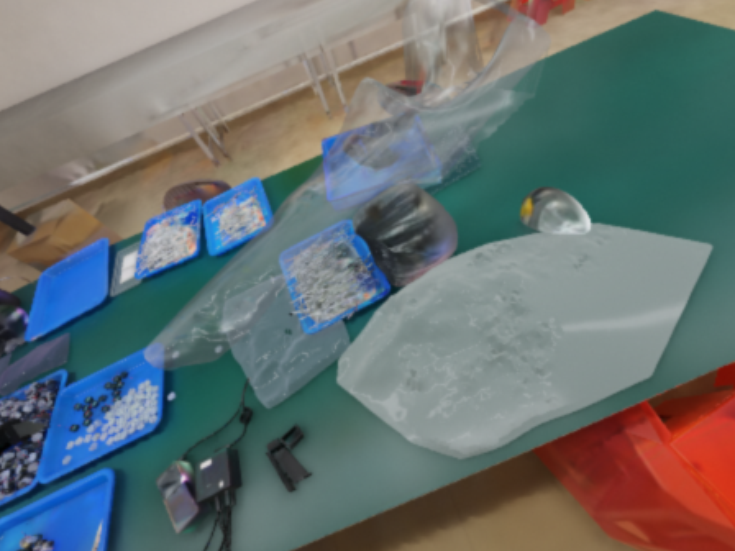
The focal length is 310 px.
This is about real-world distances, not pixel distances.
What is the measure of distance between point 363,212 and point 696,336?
72.7 centimetres

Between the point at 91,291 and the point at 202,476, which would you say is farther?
the point at 91,291

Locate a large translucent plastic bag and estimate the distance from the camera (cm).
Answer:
[451,355], 69.5 cm

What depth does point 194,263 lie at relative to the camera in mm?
1140

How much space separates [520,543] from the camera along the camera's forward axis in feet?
3.548

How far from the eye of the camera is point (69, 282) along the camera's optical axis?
1260 millimetres

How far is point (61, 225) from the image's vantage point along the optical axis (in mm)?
1402

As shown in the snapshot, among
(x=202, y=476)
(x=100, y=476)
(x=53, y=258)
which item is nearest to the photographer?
(x=202, y=476)

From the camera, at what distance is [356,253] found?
96.9 cm

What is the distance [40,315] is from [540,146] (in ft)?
6.158

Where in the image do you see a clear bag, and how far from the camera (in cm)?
(361, 163), 83.4 cm

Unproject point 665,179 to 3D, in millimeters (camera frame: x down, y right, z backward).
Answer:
(-263, 807, -844)

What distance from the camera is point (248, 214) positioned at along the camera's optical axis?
1.175 m

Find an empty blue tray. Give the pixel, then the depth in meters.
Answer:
(91, 266), 1.286 meters

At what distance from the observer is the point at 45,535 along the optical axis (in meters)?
0.739

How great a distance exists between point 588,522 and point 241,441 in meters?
1.163

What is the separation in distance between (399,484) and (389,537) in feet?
2.569

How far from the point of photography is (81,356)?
102.5 centimetres

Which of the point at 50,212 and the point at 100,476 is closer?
the point at 100,476

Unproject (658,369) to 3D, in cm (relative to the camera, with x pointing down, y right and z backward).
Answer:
(18.2, 56.9, -61.7)
